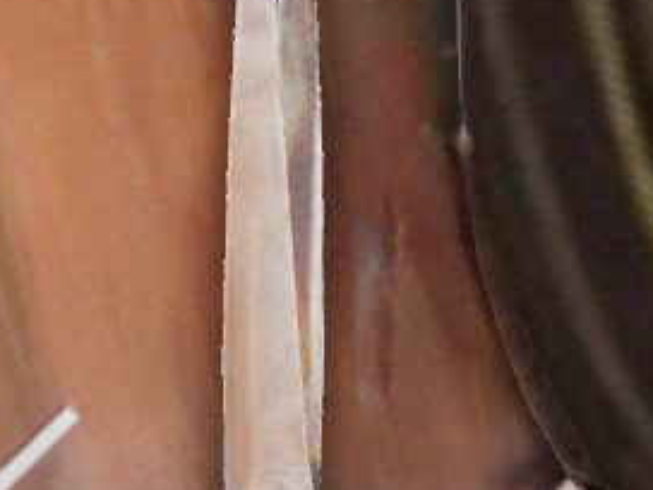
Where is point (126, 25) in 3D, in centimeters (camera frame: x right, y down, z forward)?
(-3.2, -3.3, 7.1)

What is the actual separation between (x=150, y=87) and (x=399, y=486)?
0.075m

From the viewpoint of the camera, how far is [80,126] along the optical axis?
0.068 meters

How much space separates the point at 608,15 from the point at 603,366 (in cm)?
4.3

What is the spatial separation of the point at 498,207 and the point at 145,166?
0.176 feet

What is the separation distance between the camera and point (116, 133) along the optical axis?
69 millimetres

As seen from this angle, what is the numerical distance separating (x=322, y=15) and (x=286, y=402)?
6.0 cm

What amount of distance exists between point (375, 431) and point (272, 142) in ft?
0.156

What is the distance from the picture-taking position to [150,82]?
7.0cm

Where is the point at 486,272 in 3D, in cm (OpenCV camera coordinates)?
(2.4, 0.5, 6.9)

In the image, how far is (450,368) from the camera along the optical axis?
70 millimetres

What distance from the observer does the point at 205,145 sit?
70 millimetres

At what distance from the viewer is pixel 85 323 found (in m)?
0.064

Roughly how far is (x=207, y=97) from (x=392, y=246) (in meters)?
0.037

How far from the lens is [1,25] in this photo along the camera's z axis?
2.70 inches

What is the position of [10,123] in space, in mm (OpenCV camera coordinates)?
(-50, -18, 67)

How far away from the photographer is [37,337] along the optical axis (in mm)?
63

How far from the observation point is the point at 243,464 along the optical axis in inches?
2.31
